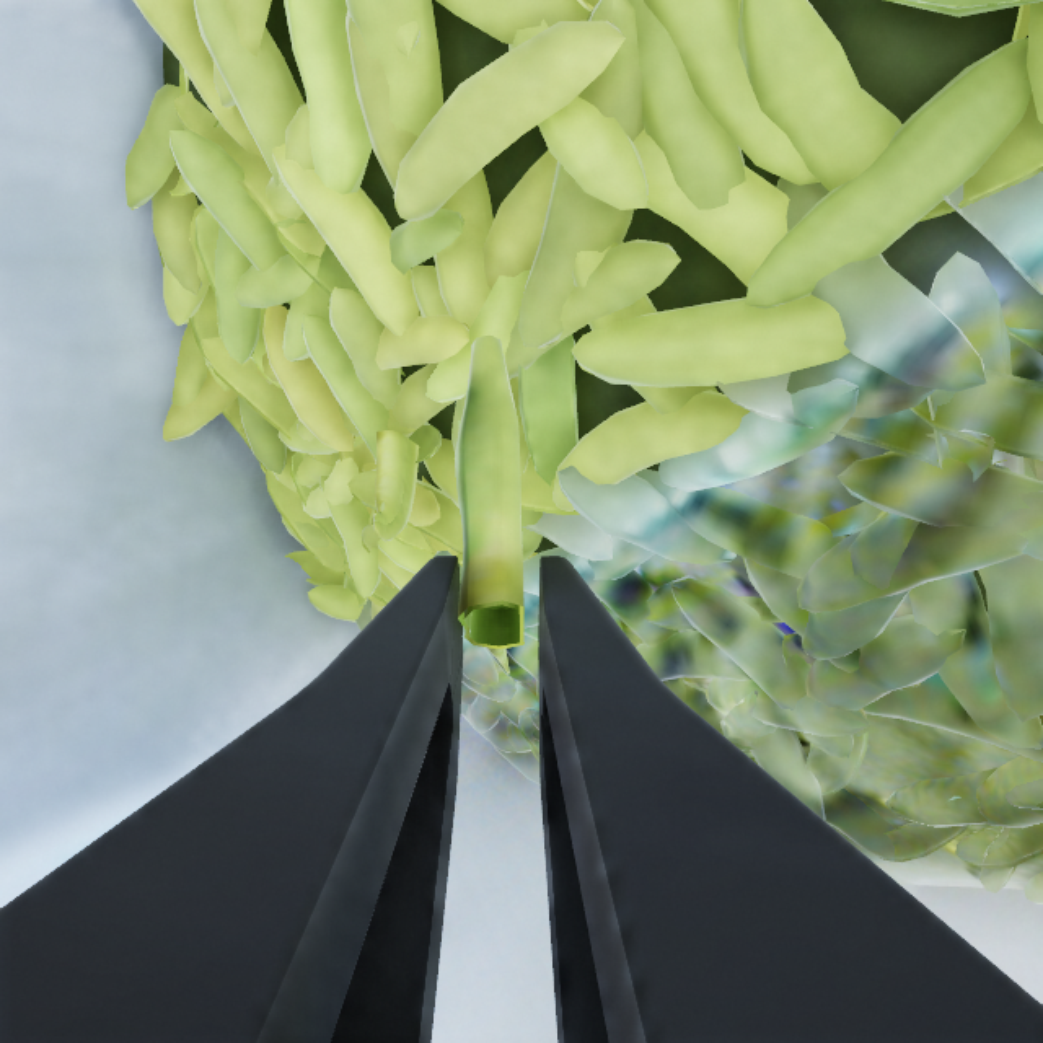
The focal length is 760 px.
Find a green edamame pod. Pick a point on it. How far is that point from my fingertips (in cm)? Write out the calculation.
Where the fingertips would meet: at (500, 598), depth ≈ 9.1 cm
Green edamame pod: at (479, 506), depth ≈ 7.7 cm
Forward = object depth − fingertip depth = 7.7 − 9.1 = -1.4 cm
Right of the fingertips ≈ -0.2 cm
Down from the fingertips ≈ -1.1 cm
Distance = √(forward² + right² + down²) = √((-1.4)² + (-0.2)² + (-1.1)²) = 1.8 cm
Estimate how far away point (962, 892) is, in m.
0.19
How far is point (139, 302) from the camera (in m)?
0.20
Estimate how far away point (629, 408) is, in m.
0.14
